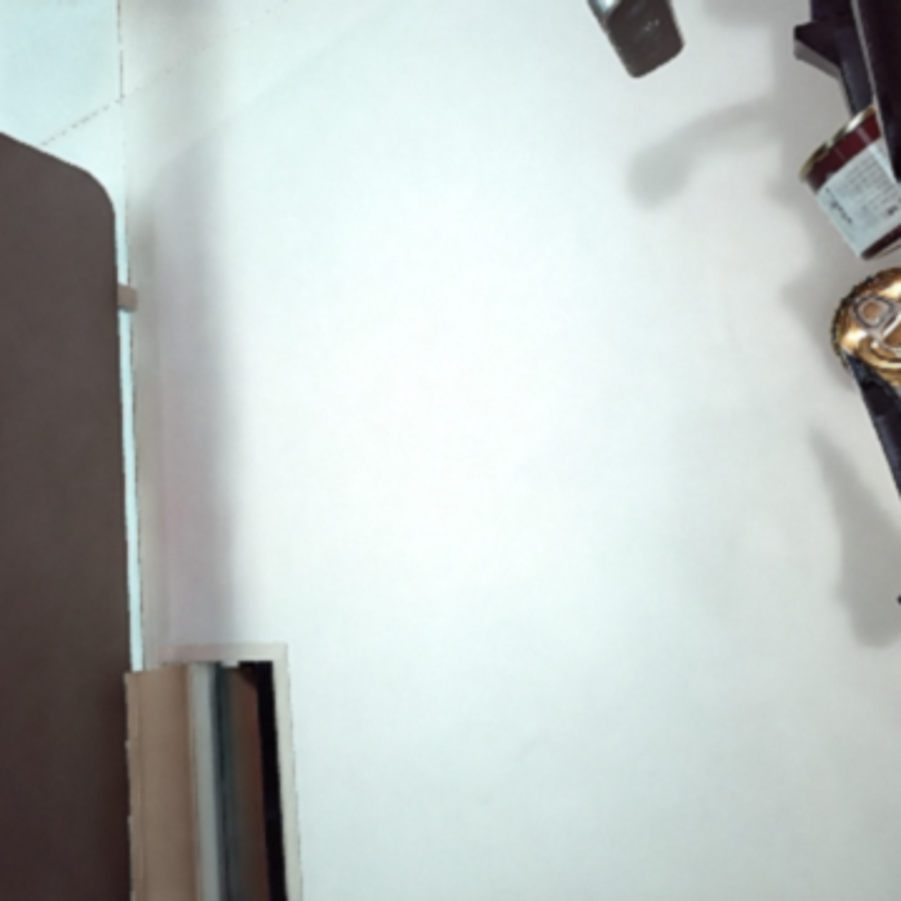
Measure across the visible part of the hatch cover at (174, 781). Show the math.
True size ≈ 7.0 cm
Edge pixels: (127, 783), (219, 780)
Size in pixels = √((219 - 127)² + (783 - 780)²) = 92 px
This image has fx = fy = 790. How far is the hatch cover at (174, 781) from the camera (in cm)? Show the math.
Depth = focal length · true size / size in pixels = 790 · 7.0 / 92 = 60.1 cm
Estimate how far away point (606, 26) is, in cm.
27.5
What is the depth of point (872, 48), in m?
0.229
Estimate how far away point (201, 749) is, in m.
0.623
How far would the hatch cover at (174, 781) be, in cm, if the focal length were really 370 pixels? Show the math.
Depth = focal length · true size / size in pixels = 370 · 7.0 / 92 = 28.2 cm
